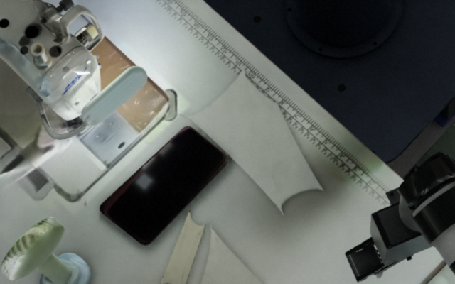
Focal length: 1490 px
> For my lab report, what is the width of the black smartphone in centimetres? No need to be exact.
8
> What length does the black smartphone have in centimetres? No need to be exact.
15
